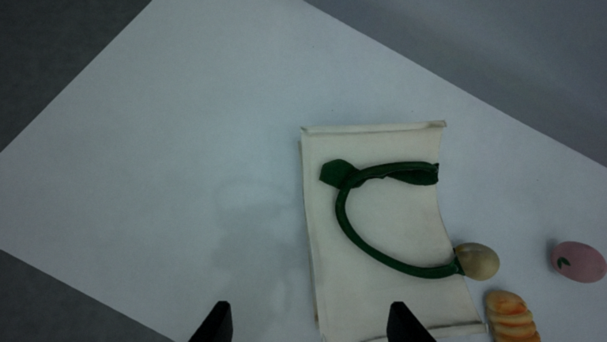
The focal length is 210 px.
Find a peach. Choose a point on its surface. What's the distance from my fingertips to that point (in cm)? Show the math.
Where the fingertips would meet: pixel (310, 315), depth ≈ 10.7 cm
Peach: pixel (586, 267), depth ≈ 35.7 cm
Ahead = object depth - fingertip depth = 35.7 - 10.7 = 25.0 cm
Right of the fingertips ≈ 46.5 cm
Down from the fingertips ≈ 8.7 cm
Total distance = √(ahead² + right² + down²) = √(25.0² + 46.5² + 8.7²) = 53.5 cm
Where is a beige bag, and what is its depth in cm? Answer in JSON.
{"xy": [370, 179], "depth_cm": 33.8}
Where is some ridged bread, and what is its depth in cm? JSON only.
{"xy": [502, 315], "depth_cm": 34.7}
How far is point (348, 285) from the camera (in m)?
0.297
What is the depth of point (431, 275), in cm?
30.2
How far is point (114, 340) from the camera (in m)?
0.885
